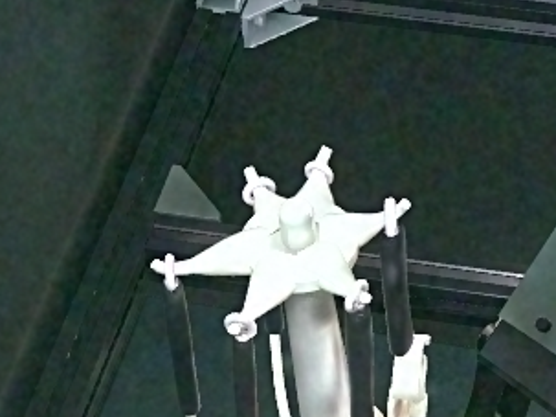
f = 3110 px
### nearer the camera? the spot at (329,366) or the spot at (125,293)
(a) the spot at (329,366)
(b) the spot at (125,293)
a

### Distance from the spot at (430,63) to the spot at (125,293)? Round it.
0.2 m

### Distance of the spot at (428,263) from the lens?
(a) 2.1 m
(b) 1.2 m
b

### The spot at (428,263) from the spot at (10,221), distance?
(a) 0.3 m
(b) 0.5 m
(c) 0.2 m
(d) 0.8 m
c

